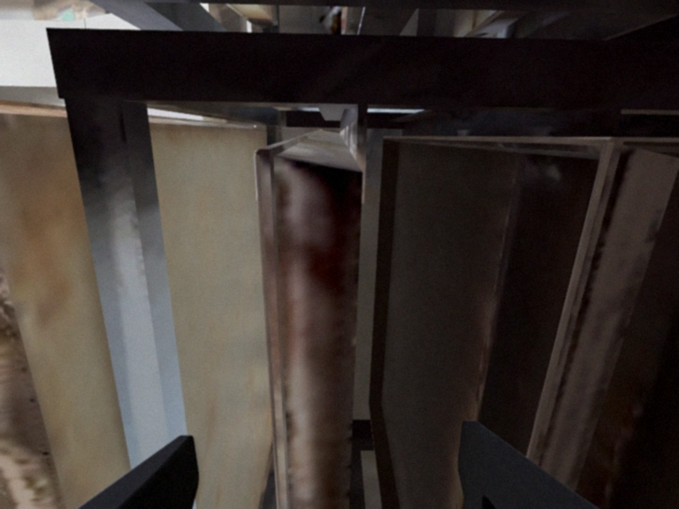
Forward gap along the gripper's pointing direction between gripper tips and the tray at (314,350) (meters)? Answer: 0.018 m
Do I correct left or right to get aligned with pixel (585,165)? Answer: Right
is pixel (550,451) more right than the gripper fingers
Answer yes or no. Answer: Yes
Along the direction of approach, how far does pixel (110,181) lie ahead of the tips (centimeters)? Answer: 6.1 cm
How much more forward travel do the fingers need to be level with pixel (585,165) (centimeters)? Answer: 6.7 cm
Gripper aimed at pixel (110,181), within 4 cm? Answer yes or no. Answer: No
